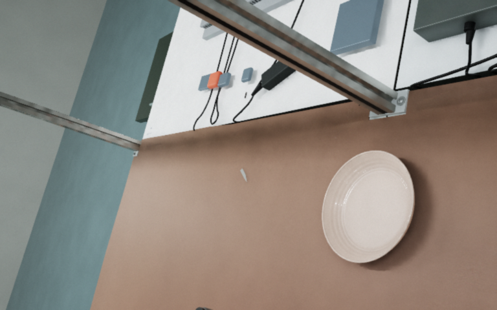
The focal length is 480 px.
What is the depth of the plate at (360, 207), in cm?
81.8
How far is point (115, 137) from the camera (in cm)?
180.2
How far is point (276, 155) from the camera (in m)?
1.121
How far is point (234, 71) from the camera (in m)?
1.437
